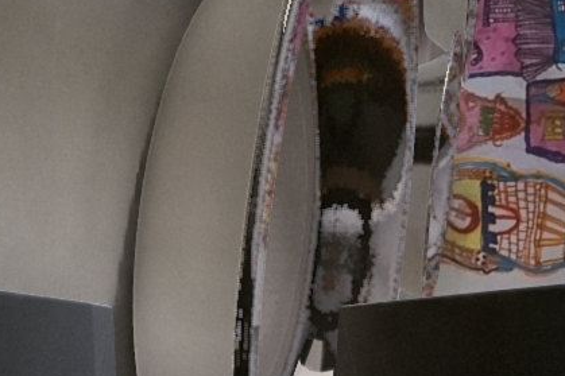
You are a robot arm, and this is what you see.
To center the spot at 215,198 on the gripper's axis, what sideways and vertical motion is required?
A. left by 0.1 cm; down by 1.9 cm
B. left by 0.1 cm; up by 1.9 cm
B
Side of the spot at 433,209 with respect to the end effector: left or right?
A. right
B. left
A
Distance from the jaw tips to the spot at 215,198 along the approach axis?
1.2 cm.
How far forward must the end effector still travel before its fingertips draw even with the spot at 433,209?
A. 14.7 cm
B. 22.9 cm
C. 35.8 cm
C
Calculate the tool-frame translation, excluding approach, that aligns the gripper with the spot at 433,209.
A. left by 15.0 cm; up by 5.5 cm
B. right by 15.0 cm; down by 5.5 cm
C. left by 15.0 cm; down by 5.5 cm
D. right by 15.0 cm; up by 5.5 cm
B
